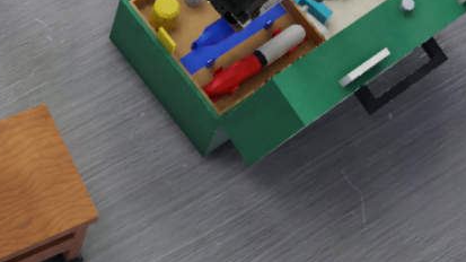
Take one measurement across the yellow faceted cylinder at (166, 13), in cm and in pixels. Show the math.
Real size ≈ 2.6 cm
Endpoints: (151, 9), (178, 16)
Size in the image = √((178 - 151)² + (16 - 9)²) = 28 px
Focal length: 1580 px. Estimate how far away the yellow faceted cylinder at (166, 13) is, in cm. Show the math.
Depth = focal length · real size / size in the image = 1580 · 2.6 / 28 = 146.7 cm
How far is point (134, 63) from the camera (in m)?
1.512
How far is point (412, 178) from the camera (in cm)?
153.2
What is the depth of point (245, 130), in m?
1.384
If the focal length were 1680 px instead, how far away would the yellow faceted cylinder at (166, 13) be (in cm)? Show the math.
Depth = focal length · real size / size in the image = 1680 · 2.6 / 28 = 156.0 cm
